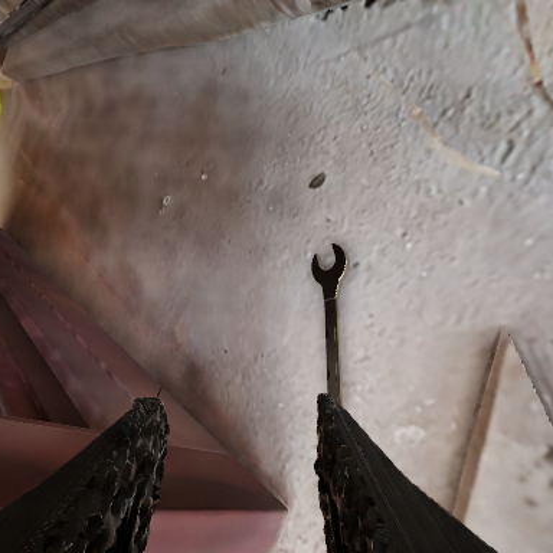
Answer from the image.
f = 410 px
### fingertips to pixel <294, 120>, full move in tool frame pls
1.3 in right, 1.4 in up, 12.9 in forward.

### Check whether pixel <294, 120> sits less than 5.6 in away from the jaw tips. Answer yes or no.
No.

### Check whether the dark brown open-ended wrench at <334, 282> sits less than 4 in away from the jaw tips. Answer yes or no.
No.

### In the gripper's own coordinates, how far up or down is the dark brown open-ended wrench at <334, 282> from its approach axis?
2.4 in down.

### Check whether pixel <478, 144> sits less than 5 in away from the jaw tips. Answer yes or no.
No.

